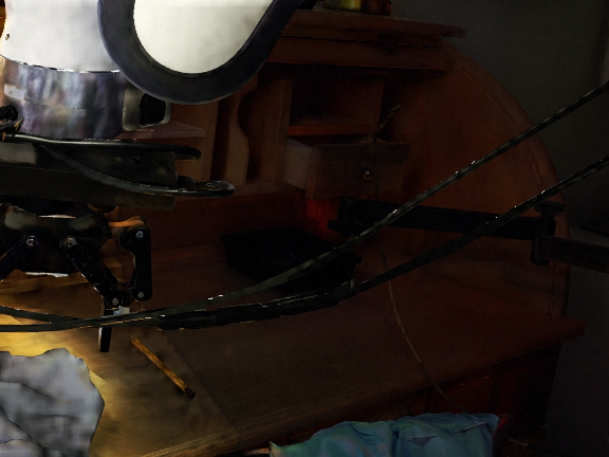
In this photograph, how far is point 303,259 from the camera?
157.9 cm

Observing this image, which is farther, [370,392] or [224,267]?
[224,267]

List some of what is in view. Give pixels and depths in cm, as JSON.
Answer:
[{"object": "yellow pencil", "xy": [184, 386], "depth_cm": 106.1}]

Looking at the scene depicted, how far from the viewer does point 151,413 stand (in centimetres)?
100.3

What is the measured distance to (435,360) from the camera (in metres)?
1.263

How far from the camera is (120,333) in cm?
120.1

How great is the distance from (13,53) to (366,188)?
3.058 ft

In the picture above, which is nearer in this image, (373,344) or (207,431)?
(207,431)

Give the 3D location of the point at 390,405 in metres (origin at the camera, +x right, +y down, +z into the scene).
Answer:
(0.109, 0.224, 1.196)

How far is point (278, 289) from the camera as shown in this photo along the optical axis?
1433 millimetres

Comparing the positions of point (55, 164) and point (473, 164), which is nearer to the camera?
point (473, 164)

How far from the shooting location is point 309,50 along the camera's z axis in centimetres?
136.4

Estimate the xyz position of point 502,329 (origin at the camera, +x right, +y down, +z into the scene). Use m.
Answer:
(0.297, 0.151, 1.421)

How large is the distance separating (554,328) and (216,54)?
42.05 inches

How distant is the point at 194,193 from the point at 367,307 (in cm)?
90.3

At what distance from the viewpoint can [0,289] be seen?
4.164 ft

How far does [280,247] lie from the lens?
160.7cm

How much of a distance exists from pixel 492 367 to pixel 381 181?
1.116ft
